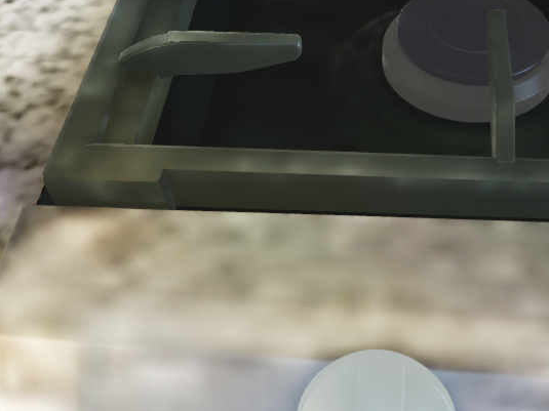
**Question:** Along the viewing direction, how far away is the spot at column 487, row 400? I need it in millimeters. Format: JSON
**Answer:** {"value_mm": 201}

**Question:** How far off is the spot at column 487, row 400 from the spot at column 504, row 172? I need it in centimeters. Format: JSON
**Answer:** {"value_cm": 7.8}

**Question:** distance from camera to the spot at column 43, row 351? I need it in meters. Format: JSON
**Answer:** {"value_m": 0.228}

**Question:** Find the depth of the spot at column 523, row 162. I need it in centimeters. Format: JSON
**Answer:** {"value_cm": 23.3}

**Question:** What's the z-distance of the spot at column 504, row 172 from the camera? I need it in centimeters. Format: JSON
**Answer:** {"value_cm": 23.1}

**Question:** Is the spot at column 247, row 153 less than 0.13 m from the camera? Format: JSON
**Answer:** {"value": false}

